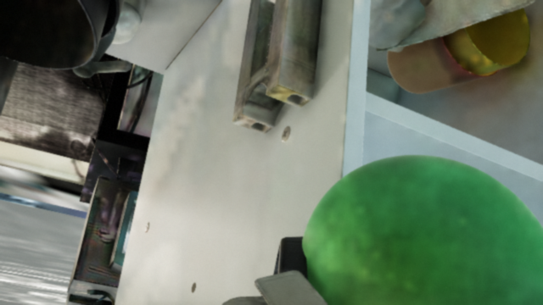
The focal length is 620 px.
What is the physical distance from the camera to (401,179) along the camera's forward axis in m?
0.137

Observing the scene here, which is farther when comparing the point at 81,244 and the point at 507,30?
the point at 81,244

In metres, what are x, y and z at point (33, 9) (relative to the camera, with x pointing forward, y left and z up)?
(0.375, 0.143, 0.086)

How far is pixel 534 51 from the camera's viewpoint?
0.503 metres

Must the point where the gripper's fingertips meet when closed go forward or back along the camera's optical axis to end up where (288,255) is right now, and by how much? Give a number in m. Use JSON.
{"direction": "back", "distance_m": 0.019}

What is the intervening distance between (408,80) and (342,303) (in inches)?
17.56

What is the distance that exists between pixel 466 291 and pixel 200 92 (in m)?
0.317

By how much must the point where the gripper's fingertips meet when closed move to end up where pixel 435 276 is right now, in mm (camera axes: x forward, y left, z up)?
(-43, 6, 6)

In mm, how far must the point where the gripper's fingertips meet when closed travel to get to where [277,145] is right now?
127

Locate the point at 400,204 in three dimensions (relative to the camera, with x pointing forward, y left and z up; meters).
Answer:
(0.131, -0.027, -0.011)

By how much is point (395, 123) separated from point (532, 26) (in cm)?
32.1

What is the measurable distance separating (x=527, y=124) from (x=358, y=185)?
39.0cm

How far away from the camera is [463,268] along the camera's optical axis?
123 millimetres

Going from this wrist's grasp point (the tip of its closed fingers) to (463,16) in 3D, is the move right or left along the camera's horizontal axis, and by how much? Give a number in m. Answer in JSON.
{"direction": "right", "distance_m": 0.106}

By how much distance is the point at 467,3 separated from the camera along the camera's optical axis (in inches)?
18.31

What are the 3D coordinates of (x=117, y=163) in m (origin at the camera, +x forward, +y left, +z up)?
(1.899, 0.470, -0.032)

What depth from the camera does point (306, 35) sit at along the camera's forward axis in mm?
275

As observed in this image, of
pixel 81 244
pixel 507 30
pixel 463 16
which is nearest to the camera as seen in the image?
pixel 463 16

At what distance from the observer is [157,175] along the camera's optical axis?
45.3cm

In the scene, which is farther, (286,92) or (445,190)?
(286,92)

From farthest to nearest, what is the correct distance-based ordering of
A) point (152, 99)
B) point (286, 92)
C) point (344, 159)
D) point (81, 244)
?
point (152, 99) > point (81, 244) > point (286, 92) > point (344, 159)

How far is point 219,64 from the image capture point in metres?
0.401

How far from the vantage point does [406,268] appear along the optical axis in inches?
4.90

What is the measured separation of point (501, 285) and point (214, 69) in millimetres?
308

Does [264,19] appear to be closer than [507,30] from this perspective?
Yes

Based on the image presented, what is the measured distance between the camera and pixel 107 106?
5.924 feet
